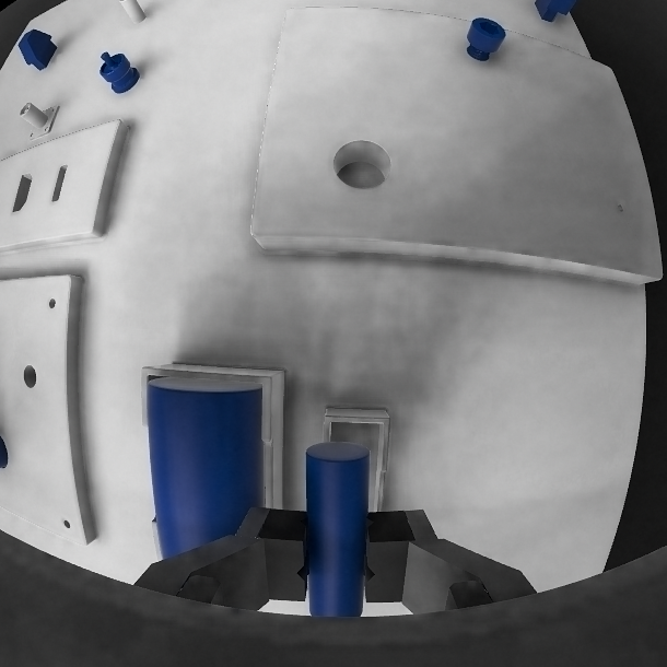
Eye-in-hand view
How far does the camera sit from the small blue grooved cylinder at (118,65)?
10.0 centimetres

Is the thin blue rod at (347,550) nearer to the camera than point (85,541), or the other way round?
The thin blue rod at (347,550)

What depth does the camera see point (72,59) at?
11.8 centimetres

